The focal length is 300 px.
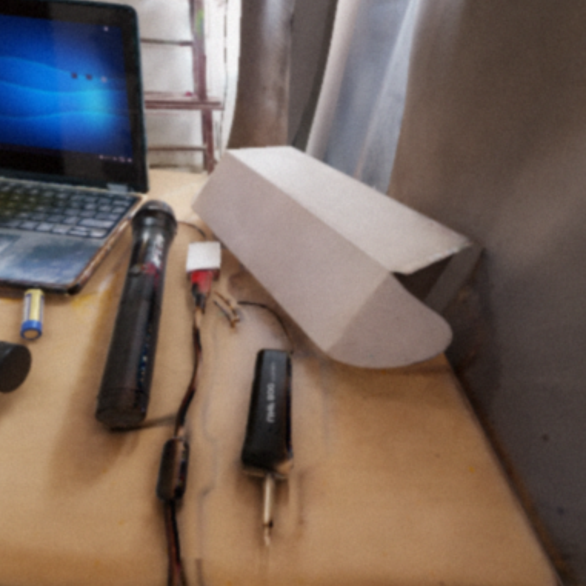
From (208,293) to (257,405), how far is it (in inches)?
4.84

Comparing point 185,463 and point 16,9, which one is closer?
point 185,463

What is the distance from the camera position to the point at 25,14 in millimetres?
295

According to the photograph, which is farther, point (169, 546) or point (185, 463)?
point (185, 463)

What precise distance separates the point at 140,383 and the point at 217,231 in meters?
0.196

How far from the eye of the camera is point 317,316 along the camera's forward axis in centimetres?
24.5

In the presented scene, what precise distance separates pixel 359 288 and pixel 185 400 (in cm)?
14.7

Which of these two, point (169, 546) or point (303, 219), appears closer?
point (169, 546)

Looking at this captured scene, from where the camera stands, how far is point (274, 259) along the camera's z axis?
279mm

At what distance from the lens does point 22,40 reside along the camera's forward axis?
30.6 centimetres

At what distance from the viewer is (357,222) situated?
26.1 centimetres

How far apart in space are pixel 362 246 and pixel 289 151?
0.735ft

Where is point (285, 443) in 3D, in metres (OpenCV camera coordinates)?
(-0.006, 0.091, 0.186)

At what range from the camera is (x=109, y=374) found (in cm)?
18.2

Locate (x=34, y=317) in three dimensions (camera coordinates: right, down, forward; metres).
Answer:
(-0.213, 0.021, 0.222)

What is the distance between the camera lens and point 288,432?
191 millimetres

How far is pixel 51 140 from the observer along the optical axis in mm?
361
